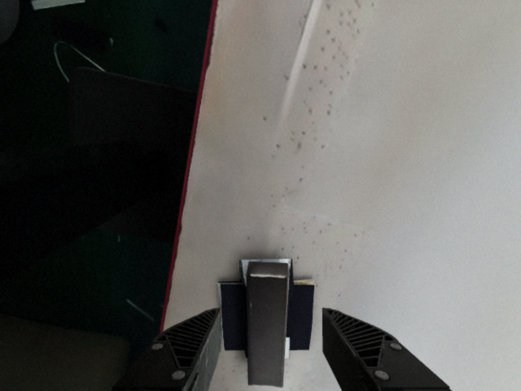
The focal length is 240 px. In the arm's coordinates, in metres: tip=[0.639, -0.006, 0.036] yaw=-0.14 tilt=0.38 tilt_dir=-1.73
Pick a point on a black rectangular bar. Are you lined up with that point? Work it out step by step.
Black rectangular bar: at (267, 366)
Spot straight below the gripper: (267, 245)
Offset right in the image ≈ 0.001 m
Offset up in the image ≈ -0.134 m
Image right, in the arm's axes = (cos(yaw), sin(yaw)) = (cos(-0.14), sin(-0.14)) = (0.990, -0.140)
Image up, in the arm's axes = (-sin(yaw), cos(yaw)) = (0.140, 0.990)
Move = offset right × image right + offset up × image up = 0.001 × (0.990, -0.140) + (-0.134) × (0.140, 0.990) = (-0.018, -0.133) m
Goal = tip + move = (0.639, -0.006) + (-0.018, -0.133) = (0.621, -0.139) m
Length of the move = √((-0.018)² + (-0.133)²) = 0.134 m
Lined up (within 0.02 m)? 0.134 ≥ 0.02, so no
